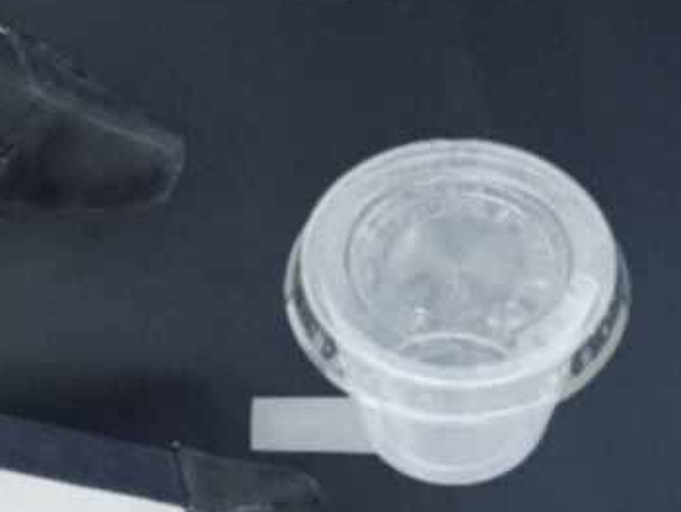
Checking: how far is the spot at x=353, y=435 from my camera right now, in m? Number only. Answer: 0.604
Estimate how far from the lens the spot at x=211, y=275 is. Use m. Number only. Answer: 0.623
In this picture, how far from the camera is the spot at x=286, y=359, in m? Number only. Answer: 0.613
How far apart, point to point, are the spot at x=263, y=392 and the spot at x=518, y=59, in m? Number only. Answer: 0.075
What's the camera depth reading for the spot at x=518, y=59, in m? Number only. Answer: 0.650
